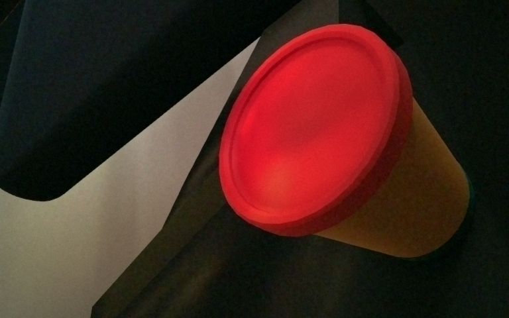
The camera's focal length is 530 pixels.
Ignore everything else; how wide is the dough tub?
5.8 cm
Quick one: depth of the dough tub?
13.9 cm
